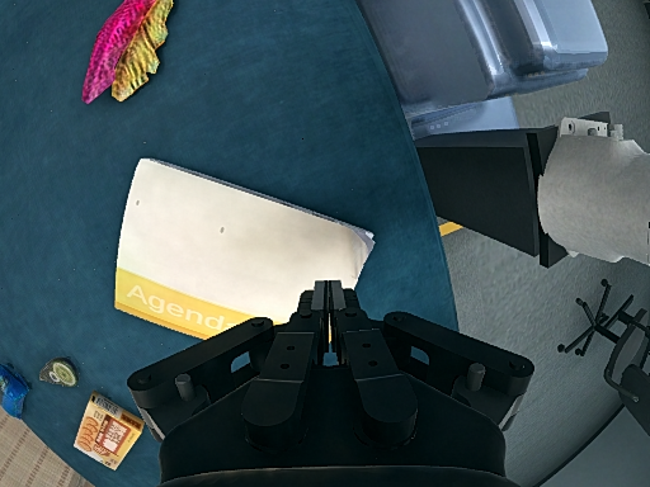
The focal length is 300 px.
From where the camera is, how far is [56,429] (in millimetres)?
265

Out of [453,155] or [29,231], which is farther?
[453,155]

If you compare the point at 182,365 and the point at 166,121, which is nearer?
the point at 182,365

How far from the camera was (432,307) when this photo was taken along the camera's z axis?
0.980 ft

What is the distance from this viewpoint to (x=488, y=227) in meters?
0.401

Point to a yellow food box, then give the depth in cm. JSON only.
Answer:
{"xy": [104, 417], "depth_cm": 24.6}

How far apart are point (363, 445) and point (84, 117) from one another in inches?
11.85

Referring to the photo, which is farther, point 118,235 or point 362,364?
point 118,235

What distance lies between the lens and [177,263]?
0.224m

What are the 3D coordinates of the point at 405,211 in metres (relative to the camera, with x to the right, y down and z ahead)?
(0.073, -0.029, 0.263)

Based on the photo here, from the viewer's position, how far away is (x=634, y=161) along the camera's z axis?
0.547 ft

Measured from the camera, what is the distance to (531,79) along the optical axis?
0.945ft

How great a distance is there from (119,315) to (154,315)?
0.045 m

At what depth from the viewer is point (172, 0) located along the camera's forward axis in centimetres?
16.5

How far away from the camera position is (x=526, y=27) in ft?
0.709

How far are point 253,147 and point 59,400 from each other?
42.8 cm

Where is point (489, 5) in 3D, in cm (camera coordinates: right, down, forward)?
(19.9, -28.9, 24.0)

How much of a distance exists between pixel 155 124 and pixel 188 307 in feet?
0.520
